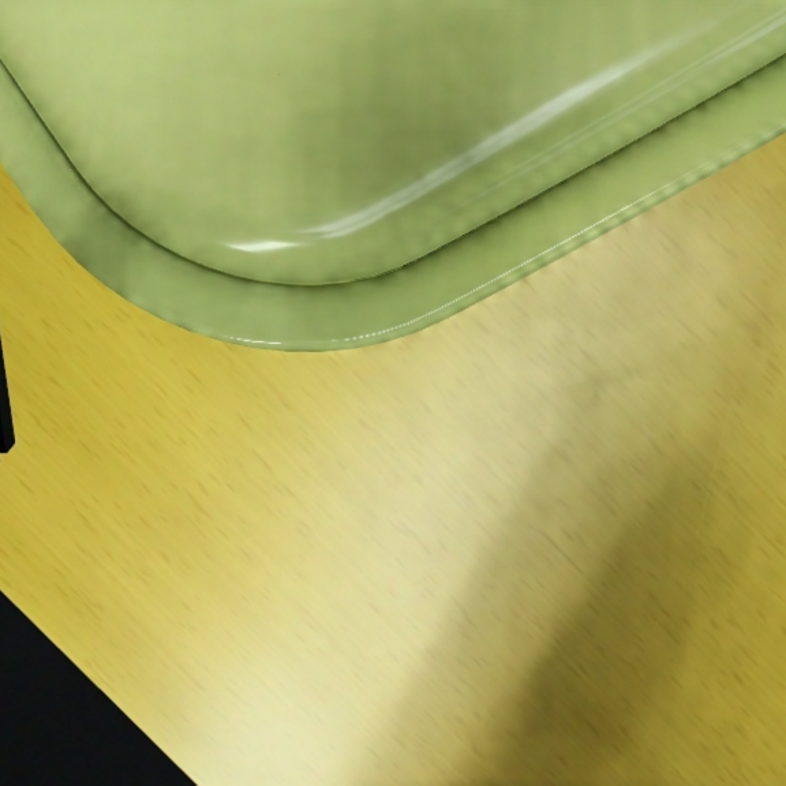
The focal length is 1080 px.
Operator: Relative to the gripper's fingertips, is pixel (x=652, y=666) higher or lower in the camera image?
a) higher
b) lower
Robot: b
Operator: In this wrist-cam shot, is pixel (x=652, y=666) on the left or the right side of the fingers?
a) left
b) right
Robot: b
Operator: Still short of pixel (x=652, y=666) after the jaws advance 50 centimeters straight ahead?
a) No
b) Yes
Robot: a
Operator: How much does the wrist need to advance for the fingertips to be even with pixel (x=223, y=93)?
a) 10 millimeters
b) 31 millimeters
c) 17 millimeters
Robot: b
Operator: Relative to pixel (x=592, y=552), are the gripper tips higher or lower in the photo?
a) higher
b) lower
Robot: a
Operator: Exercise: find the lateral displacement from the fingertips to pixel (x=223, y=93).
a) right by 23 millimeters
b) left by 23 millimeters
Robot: b
